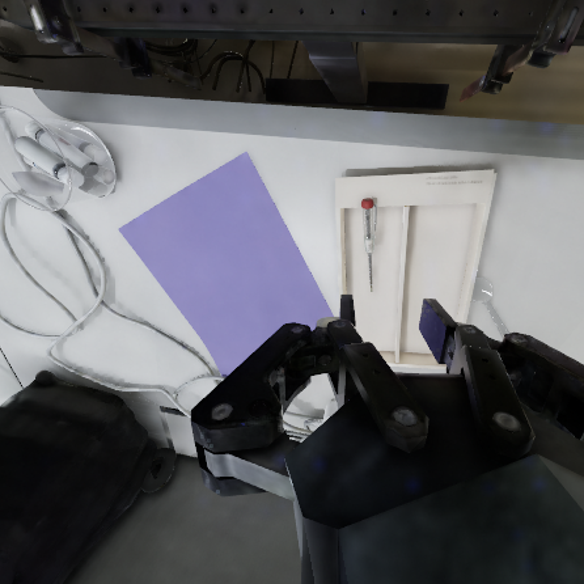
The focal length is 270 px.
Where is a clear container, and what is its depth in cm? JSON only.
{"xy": [7, 163], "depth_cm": 34.9}
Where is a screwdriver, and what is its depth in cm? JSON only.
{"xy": [367, 207], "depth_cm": 32.3}
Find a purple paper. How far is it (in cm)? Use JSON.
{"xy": [200, 265], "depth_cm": 43.9}
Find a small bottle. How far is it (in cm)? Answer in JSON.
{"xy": [56, 165], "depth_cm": 33.6}
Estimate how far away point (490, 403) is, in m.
0.073
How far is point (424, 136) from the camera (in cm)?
32.1
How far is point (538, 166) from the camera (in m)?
0.315
